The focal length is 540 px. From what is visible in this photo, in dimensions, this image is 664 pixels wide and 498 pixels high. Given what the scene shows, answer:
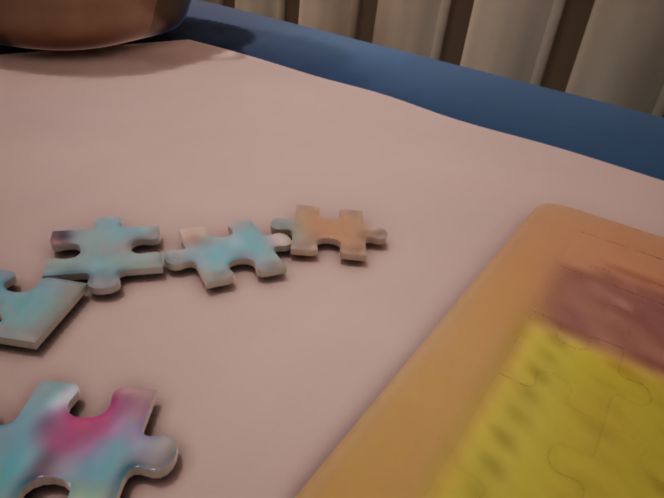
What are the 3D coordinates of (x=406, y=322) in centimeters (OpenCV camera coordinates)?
(1.8, 1.8, 13.1)

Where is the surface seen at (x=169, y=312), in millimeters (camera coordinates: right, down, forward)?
(-37, 15, 124)

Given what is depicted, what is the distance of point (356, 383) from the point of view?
0.112 m

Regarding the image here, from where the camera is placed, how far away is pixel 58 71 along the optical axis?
277 millimetres

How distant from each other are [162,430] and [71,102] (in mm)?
193

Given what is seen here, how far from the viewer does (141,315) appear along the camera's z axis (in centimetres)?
12.2

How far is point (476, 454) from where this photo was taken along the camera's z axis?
9.2 centimetres

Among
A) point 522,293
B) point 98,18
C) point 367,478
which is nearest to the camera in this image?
point 367,478

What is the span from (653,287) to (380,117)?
0.516ft

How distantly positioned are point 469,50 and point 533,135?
0.166m

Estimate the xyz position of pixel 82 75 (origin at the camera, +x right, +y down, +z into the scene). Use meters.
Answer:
(-0.127, -0.088, 0.275)

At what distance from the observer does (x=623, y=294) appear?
14.0 centimetres

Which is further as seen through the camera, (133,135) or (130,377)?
(133,135)

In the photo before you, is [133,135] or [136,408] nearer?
[136,408]

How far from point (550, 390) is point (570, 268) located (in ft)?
0.173

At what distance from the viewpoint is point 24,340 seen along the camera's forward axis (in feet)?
0.349

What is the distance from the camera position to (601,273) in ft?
0.486

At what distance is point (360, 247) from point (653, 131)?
9.53 inches

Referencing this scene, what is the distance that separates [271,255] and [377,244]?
0.107 ft

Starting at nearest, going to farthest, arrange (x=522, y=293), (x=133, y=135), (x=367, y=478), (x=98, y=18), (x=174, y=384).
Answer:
(x=367, y=478) → (x=174, y=384) → (x=522, y=293) → (x=133, y=135) → (x=98, y=18)

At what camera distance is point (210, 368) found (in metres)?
0.111

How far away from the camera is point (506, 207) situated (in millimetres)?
193
